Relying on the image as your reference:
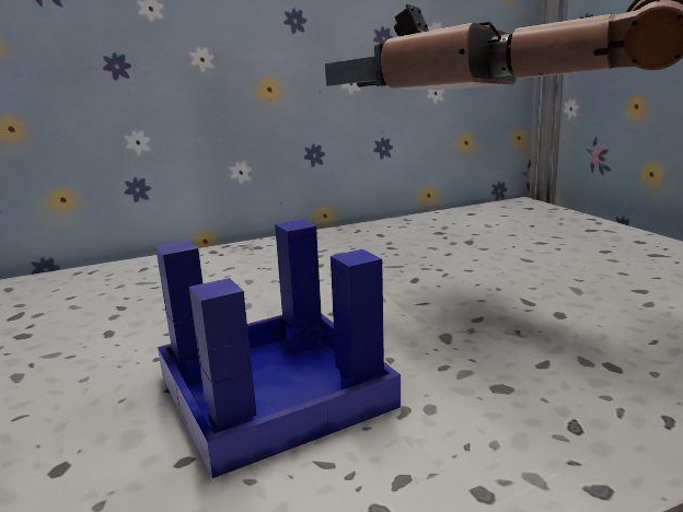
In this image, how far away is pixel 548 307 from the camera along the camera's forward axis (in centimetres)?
64.3

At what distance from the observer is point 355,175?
999mm

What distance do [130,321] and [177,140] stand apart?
0.338m

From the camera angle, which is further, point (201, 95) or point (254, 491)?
point (201, 95)

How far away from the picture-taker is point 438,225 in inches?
38.32

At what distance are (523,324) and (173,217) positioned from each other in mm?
563

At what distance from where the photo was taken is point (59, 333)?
63.0cm

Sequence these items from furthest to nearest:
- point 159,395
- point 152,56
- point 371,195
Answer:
point 371,195 → point 152,56 → point 159,395

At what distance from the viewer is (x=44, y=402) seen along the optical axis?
19.63 inches

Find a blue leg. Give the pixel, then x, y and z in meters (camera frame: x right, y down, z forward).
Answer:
(212, 328), at (-0.087, 0.049, 0.377)

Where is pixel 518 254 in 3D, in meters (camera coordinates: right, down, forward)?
(0.259, -0.002, 0.819)

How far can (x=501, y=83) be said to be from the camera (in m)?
0.546

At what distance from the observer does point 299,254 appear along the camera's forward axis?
524 mm

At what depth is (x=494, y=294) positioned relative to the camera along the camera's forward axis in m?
0.684

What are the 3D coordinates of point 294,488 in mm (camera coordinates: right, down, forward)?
(-32, 161, 385)

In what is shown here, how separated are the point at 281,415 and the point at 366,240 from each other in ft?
1.728

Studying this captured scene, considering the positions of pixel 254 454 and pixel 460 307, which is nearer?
pixel 254 454

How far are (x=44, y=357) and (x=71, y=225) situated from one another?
1.034ft
